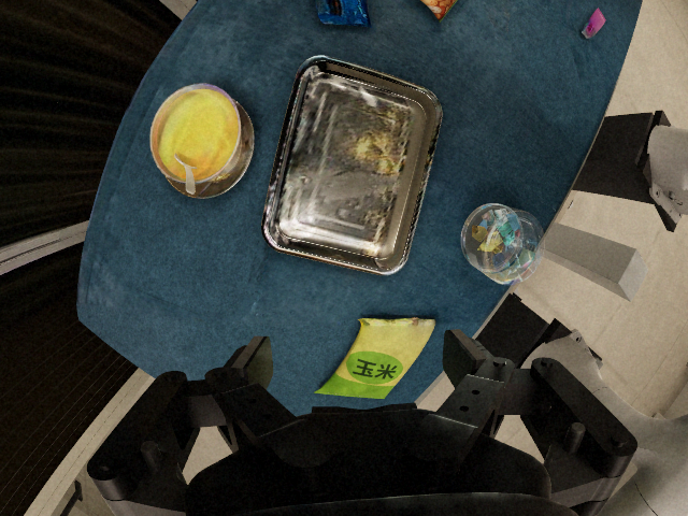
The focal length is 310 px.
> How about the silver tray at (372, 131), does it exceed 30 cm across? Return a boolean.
false
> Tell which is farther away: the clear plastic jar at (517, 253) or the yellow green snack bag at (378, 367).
yellow green snack bag
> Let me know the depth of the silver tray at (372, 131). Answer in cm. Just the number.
37.1
